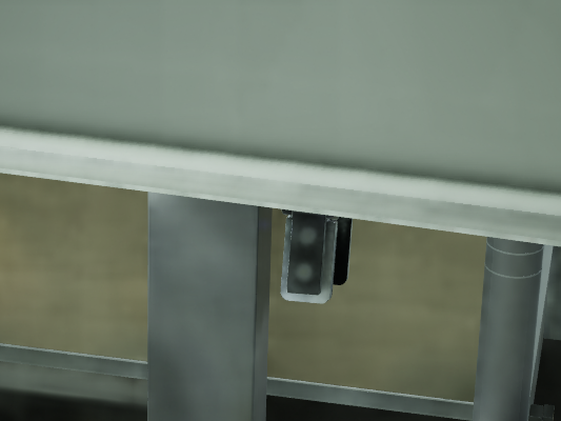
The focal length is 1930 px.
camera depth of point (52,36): 71.2 centimeters
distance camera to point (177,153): 71.5 centimeters
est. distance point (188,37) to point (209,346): 69.0 centimeters
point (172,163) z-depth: 71.6 centimeters
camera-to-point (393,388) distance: 146.1 centimeters
